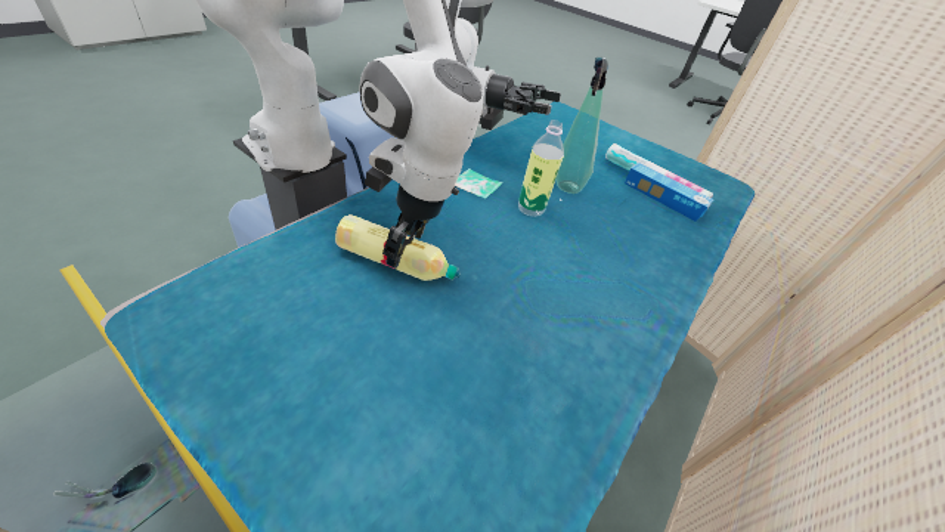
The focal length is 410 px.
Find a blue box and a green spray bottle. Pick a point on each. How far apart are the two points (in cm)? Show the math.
Blue box: pixel (651, 182), depth ~ 106.1 cm
Green spray bottle: pixel (581, 136), depth ~ 93.8 cm
Offset in the image plane ~ 23.0 cm
Depth offset = 106.1 - 93.8 = 12.3 cm
Straight-line distance = sqrt(offset in the image plane**2 + depth offset**2) = sqrt(23.0**2 + 12.3**2) = 26.1 cm
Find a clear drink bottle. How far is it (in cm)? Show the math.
Location: (538, 179)
Edges: (527, 214), (558, 121)
Span in the image = sqrt((558 - 527)**2 + (214 - 121)**2) = 98 px
True span ~ 21.1 cm
Distance from the camera = focal length * true span / span in the image = 410 * 21.1 / 98 = 88.3 cm
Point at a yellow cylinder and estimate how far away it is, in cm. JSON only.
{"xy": [359, 240], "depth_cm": 73.2}
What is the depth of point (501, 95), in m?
0.950
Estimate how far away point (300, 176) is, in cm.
93.3
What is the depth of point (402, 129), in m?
0.550
